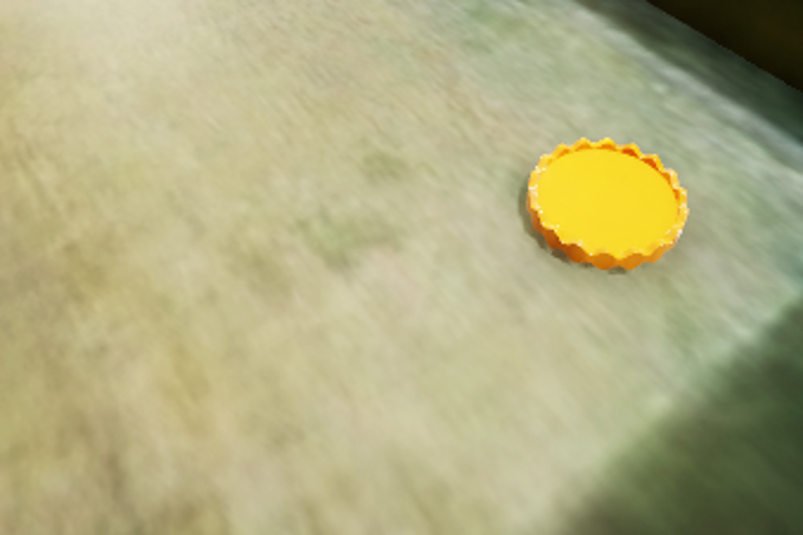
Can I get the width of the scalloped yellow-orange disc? 1.2 inches
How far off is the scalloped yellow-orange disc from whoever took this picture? 5.5 inches
